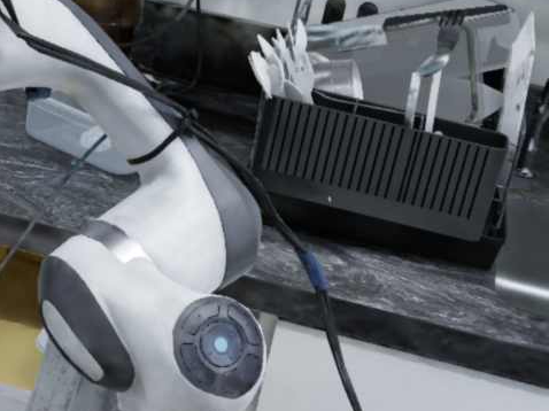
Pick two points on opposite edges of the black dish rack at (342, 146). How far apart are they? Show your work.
Actual size ≈ 15.8 cm
Edges: (369, 242), (393, 106)
Size in the image = √((393 - 369)² + (242 - 106)²) = 138 px
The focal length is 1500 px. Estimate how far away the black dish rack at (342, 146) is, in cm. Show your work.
Depth = focal length × actual size / size in the image = 1500 × 15.8 / 138 = 171.7 cm
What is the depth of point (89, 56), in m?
1.084
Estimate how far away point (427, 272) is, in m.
1.650
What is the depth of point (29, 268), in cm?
185.3
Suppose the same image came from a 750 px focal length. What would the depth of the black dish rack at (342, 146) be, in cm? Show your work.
Depth = focal length × actual size / size in the image = 750 × 15.8 / 138 = 85.9 cm
